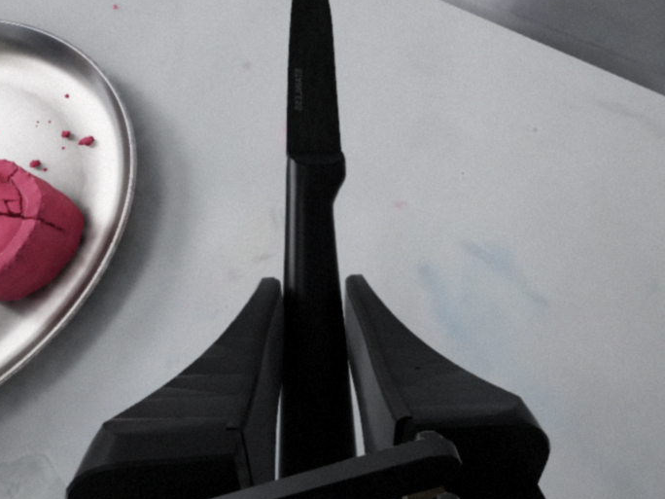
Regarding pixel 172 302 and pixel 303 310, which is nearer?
pixel 303 310

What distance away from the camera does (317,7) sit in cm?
17.1

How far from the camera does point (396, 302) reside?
0.21m

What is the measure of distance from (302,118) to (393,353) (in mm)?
104

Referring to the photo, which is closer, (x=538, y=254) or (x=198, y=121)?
(x=538, y=254)

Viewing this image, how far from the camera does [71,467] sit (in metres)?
0.18

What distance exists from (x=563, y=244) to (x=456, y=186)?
68 millimetres

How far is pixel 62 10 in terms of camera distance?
28.1cm

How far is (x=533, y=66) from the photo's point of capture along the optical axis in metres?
0.27

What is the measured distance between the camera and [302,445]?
0.11 metres

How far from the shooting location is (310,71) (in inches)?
6.25

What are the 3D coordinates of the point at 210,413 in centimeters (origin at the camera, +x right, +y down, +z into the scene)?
(-1.9, 2.5, 6.0)

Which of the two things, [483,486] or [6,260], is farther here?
[6,260]

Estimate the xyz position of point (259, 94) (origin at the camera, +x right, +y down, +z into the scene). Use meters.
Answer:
(-0.049, -0.102, 0.256)

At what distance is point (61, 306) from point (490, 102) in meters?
0.28

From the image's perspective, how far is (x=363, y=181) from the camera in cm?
23.4

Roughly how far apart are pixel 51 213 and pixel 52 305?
0.05 meters
